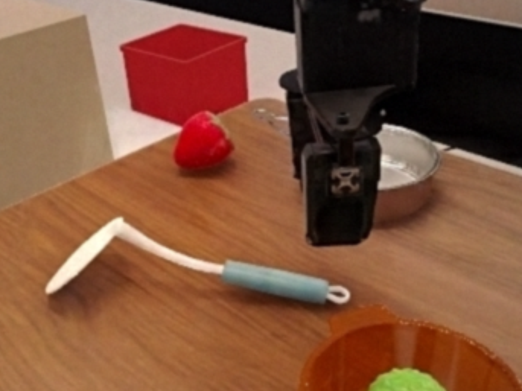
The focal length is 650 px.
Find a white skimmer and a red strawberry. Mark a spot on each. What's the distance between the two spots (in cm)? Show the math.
White skimmer: pixel (306, 288), depth ≈ 34.5 cm
Red strawberry: pixel (215, 140), depth ≈ 46.8 cm
Offset across the image ≈ 10.2 cm
Depth offset = 46.8 − 34.5 = 12.3 cm
Distance = √(offset across the image² + depth offset²) = √(10.2² + 12.3²) = 16.0 cm
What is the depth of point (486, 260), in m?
0.372
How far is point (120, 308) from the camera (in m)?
0.360
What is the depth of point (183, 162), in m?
0.480
